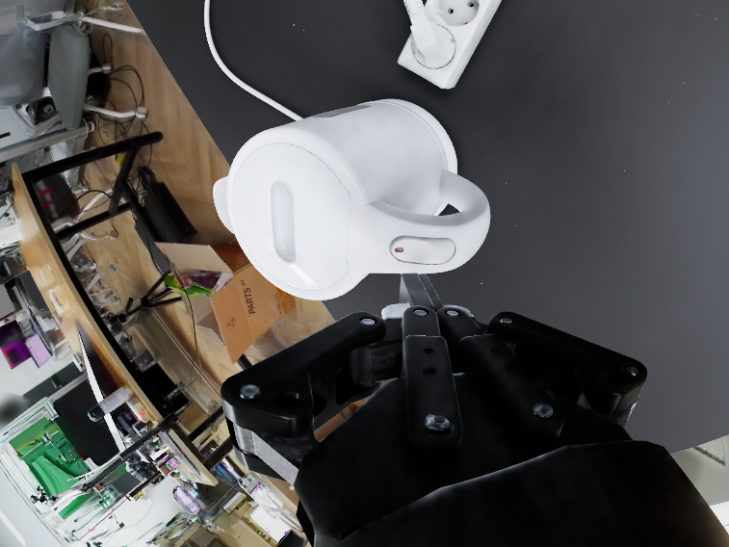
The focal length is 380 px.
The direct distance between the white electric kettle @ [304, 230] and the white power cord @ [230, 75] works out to 31.3 centimeters.
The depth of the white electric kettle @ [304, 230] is 23.3 centimeters.
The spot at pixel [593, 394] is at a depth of 9.2 centimeters.
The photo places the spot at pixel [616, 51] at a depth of 23.0 centimeters.
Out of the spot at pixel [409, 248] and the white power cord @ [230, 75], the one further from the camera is the white power cord @ [230, 75].
